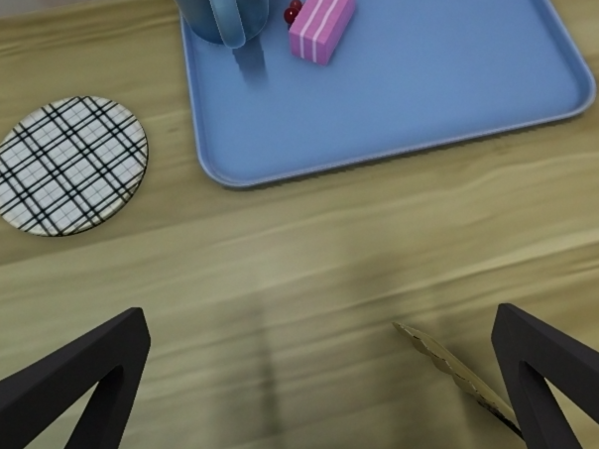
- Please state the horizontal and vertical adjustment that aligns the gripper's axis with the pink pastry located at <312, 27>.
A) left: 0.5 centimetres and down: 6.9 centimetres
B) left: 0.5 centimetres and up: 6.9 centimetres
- B
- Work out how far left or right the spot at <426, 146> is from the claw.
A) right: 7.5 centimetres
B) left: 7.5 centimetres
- A
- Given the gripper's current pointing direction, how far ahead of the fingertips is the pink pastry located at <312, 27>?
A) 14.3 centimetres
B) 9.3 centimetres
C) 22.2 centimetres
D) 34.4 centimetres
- C
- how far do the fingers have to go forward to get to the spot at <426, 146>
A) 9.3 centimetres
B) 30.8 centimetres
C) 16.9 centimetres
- C
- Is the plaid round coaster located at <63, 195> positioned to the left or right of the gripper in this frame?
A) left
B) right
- A
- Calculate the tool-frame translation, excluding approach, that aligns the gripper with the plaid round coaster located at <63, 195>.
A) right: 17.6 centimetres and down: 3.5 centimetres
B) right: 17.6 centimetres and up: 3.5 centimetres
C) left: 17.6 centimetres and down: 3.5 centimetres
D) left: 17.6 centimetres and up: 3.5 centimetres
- C
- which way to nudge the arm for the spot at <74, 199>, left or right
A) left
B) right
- A
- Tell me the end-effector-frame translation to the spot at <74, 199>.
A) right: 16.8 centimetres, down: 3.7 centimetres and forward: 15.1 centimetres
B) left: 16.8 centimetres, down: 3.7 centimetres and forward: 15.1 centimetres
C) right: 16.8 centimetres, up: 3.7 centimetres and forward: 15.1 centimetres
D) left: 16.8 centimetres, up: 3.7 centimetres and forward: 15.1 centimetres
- B
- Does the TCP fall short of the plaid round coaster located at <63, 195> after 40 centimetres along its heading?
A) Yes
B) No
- B
